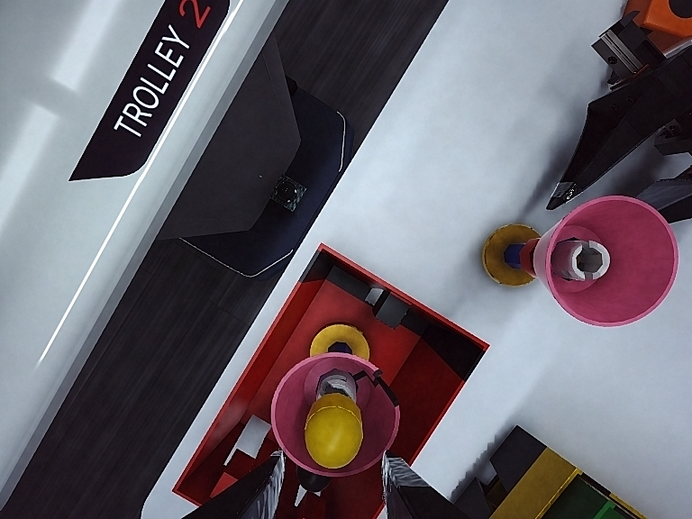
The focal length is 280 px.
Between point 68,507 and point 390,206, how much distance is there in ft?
4.992

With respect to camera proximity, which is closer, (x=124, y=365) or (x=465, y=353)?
(x=465, y=353)

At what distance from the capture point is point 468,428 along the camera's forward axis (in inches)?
9.84

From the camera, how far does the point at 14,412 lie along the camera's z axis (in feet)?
0.543

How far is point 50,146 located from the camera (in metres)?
0.150

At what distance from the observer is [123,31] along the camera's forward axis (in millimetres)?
146

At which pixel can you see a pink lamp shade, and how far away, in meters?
(643,258), 0.159 meters

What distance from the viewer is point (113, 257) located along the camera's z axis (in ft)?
0.532

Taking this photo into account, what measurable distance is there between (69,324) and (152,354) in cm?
94.5

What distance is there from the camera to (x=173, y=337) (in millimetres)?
925

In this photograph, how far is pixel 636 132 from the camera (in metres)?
0.172

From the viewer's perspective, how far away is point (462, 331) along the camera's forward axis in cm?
17.5

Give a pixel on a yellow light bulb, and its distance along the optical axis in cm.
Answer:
(331, 423), 12.8 cm

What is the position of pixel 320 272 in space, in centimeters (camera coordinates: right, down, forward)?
(-1.9, 1.0, 20.6)

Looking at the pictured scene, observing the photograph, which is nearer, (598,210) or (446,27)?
(598,210)

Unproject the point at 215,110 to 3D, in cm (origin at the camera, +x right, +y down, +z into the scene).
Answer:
(-7.7, -8.8, 16.6)

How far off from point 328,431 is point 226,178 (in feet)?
1.554

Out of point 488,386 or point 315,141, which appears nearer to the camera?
point 488,386

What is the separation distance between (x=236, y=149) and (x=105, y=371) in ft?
3.123
